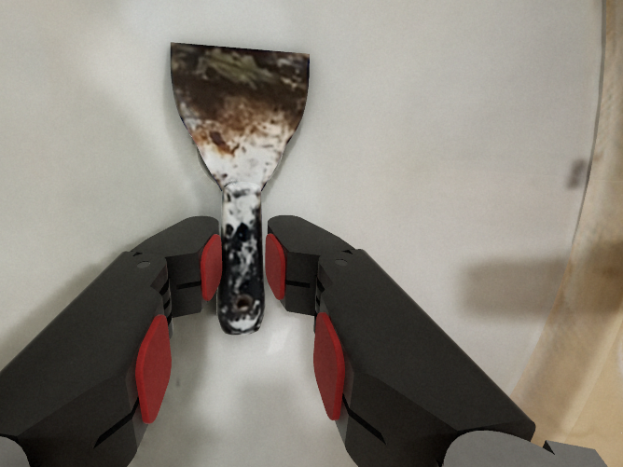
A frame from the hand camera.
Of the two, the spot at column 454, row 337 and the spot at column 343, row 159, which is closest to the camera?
That would be the spot at column 454, row 337.
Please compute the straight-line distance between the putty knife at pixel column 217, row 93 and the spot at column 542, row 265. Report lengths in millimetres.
approx 204 millimetres
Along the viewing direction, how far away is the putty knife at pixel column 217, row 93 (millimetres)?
Roughly 196 millimetres from the viewpoint.
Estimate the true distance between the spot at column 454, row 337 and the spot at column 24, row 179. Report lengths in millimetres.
I get 253 millimetres.
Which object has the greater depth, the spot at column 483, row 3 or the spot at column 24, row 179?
The spot at column 483, row 3, by depth.
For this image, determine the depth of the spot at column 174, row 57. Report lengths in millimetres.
Maybe 181 millimetres.
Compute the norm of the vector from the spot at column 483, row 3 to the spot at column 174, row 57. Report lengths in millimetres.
Roughly 183 millimetres.
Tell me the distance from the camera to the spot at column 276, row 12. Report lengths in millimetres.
The depth is 202 millimetres.
